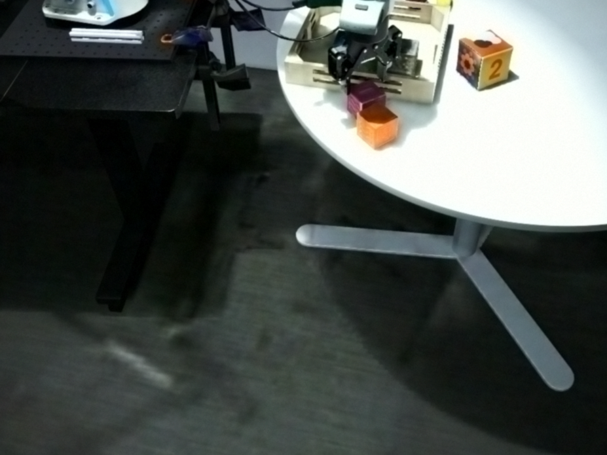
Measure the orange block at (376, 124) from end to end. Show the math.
Actual size ≈ 7.5 cm
Endpoints: (368, 106), (386, 143)
Size in pixels = √((386 − 368)² + (143 − 106)²) = 41 px
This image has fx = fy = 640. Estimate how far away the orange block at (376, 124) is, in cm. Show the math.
Distance from the camera = focal length × actual size / size in pixels = 640 × 7.5 / 41 = 117.1 cm
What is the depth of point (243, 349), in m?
1.665
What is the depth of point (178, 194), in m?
2.053
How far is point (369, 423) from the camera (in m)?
1.526
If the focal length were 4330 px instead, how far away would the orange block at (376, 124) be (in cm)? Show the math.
Distance from the camera = focal length × actual size / size in pixels = 4330 × 7.5 / 41 = 792.1 cm
